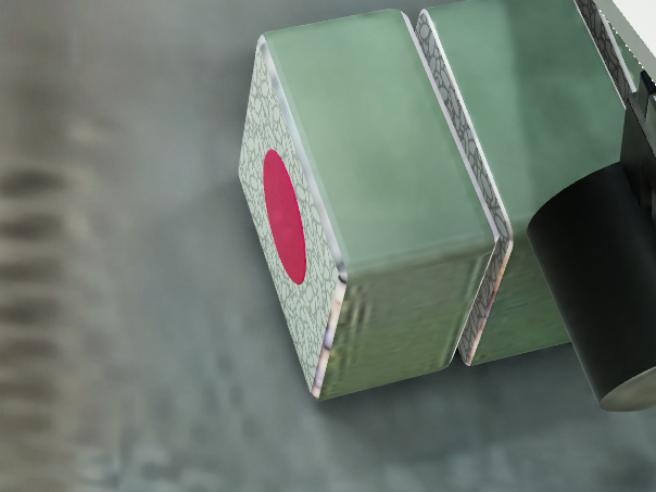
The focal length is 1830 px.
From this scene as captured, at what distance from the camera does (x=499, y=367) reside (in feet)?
0.847

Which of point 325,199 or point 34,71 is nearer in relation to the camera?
point 325,199

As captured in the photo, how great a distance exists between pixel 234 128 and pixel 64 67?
2.7 centimetres

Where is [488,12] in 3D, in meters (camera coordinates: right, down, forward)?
(0.021, -0.031, 0.242)

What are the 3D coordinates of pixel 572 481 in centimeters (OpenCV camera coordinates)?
(3.4, 3.2, 25.1)

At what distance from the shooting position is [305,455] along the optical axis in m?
0.248

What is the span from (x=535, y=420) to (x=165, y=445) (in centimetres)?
5.1

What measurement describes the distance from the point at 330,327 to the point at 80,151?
0.183 feet

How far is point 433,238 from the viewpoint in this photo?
22.4 centimetres

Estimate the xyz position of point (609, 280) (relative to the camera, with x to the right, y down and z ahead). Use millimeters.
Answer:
(26, 3, 168)

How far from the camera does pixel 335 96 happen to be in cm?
23.2

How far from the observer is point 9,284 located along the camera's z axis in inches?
10.06

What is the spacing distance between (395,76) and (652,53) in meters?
0.107

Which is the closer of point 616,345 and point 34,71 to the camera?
point 616,345

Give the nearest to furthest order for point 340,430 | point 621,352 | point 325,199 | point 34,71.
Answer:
point 621,352 → point 325,199 → point 340,430 → point 34,71

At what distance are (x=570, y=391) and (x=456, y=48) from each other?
5.3cm

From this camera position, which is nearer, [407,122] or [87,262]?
[407,122]

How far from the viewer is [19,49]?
0.900 ft

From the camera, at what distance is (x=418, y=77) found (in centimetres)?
23.5

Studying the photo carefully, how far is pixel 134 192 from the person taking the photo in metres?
0.265

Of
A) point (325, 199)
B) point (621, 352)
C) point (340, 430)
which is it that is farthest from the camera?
point (340, 430)

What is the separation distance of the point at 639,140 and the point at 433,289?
0.074 meters

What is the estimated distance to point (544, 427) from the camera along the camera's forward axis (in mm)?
255
